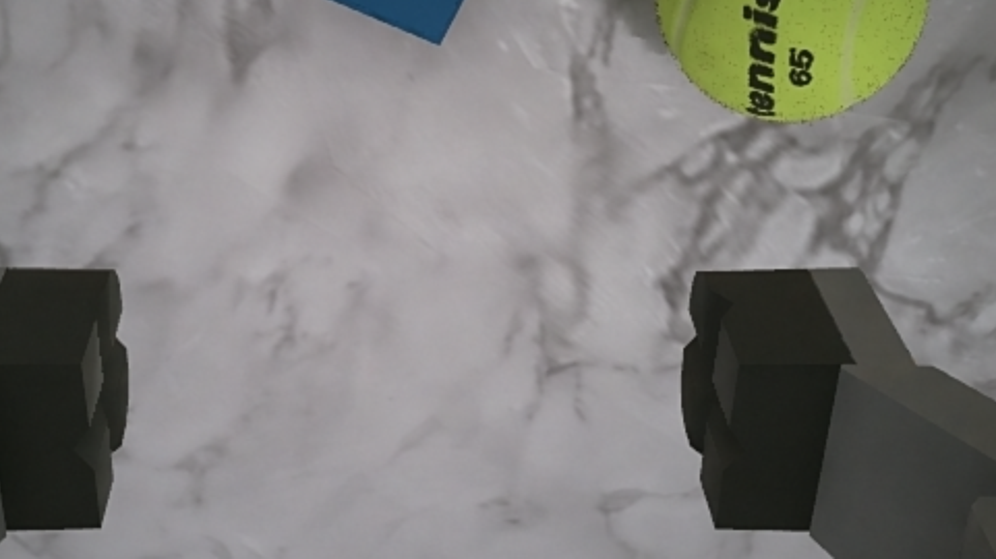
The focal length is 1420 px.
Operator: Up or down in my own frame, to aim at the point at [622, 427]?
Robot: down
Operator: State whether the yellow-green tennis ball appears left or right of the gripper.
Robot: right
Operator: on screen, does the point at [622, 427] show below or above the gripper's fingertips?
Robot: below
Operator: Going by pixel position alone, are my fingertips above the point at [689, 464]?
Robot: yes
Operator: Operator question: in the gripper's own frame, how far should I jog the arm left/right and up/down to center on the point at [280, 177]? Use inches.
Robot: left: 1.1 / down: 4.1
